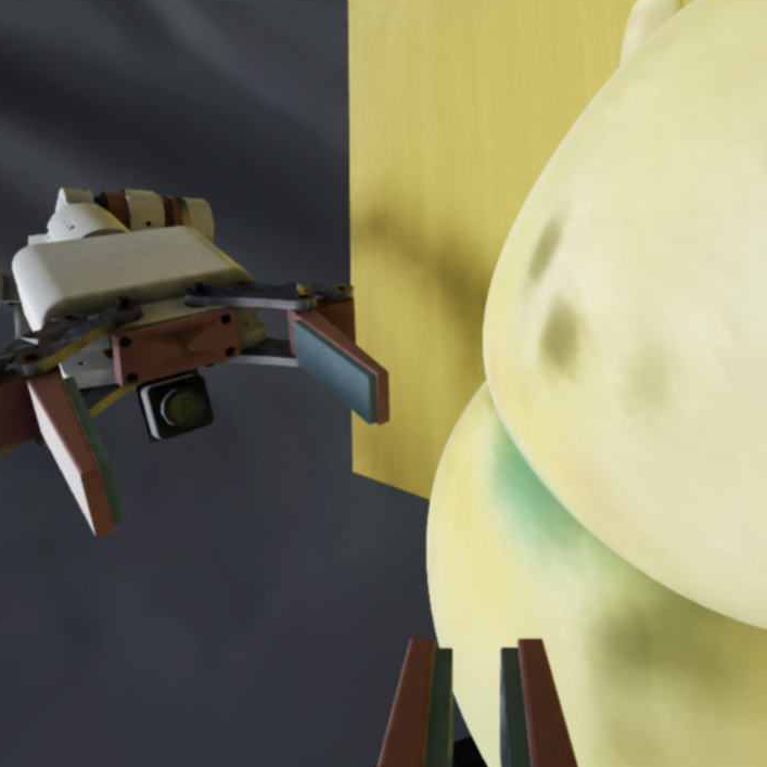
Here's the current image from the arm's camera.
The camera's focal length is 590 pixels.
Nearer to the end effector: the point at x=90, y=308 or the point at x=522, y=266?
The point at x=522, y=266

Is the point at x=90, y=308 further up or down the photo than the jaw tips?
Up

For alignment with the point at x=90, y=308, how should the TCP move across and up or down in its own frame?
Left by 0.153 m; up by 0.048 m

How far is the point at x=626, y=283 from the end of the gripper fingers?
0.077 m

